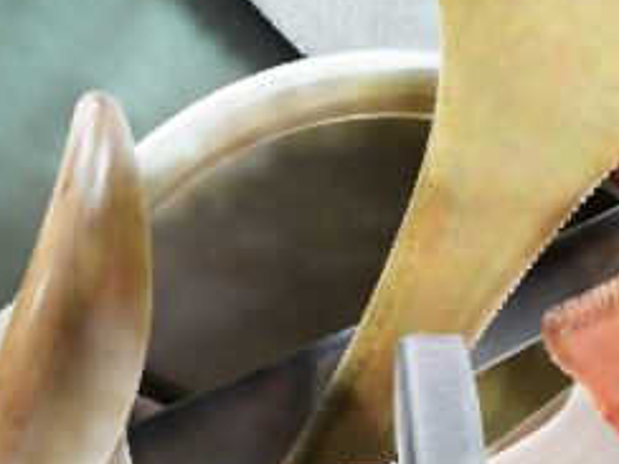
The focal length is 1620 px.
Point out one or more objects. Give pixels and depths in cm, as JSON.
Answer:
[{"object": "brown spoon", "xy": [72, 434], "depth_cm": 15.1}]

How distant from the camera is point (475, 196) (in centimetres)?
21.6

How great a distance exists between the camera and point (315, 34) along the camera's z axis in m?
0.397

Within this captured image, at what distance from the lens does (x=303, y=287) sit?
298 mm

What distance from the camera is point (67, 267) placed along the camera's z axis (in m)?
0.141

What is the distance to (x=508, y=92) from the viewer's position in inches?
8.18

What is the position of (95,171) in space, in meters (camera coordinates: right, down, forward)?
(-0.019, -0.006, 0.147)

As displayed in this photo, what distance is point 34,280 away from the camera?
0.141m

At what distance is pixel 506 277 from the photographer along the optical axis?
0.223 meters

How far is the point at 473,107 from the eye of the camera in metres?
0.209
